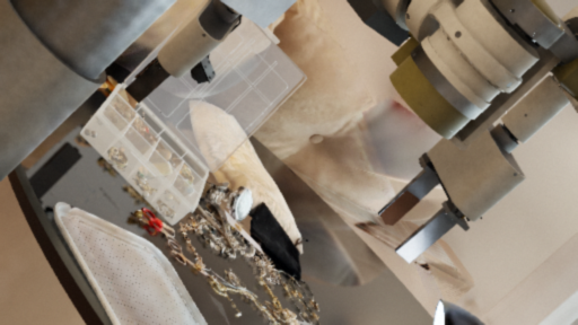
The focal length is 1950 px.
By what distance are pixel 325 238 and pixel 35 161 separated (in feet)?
2.971

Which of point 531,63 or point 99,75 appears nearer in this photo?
point 531,63

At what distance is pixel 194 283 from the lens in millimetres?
2444

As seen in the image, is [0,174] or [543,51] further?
[0,174]

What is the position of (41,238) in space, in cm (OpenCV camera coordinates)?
(-28.4, 8.7, 223.2)

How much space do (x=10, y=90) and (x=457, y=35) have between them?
0.511 metres

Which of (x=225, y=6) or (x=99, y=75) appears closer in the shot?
(x=99, y=75)

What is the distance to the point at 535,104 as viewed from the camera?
92.38 inches

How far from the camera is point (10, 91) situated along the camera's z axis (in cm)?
204.1

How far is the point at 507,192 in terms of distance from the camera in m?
2.328

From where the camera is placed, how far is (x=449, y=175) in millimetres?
2370

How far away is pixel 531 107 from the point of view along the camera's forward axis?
234.8cm

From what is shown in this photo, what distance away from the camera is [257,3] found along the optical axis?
6.637ft

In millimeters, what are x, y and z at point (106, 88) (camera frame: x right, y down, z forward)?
(-259, -105, 2768)

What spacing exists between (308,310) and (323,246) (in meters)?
0.342

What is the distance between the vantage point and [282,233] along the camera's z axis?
111.69 inches

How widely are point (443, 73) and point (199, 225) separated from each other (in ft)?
2.853

